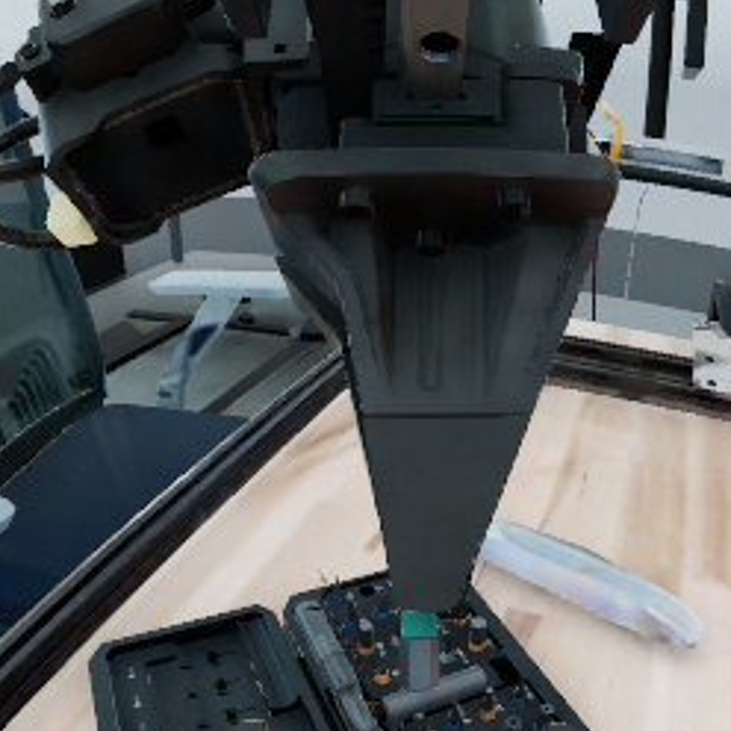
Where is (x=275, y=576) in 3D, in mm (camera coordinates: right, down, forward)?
(-48, 110, 360)

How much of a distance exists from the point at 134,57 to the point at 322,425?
0.403 metres

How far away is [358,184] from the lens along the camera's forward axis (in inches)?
4.15

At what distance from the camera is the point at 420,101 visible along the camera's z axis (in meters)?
0.105

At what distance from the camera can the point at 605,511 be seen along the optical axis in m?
0.410

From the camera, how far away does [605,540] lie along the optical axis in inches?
15.05

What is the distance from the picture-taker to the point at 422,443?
115 millimetres

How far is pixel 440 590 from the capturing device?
4.50 inches

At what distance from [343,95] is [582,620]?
0.291 m

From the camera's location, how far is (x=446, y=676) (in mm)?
265

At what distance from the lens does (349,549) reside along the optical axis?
14.96 inches

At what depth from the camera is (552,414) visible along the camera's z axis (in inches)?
20.91

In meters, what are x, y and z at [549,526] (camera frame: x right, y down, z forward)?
(0.108, 0.092, 0.397)

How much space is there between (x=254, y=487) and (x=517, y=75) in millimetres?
367

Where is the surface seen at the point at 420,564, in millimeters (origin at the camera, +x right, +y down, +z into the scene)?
(9, 33, 115)
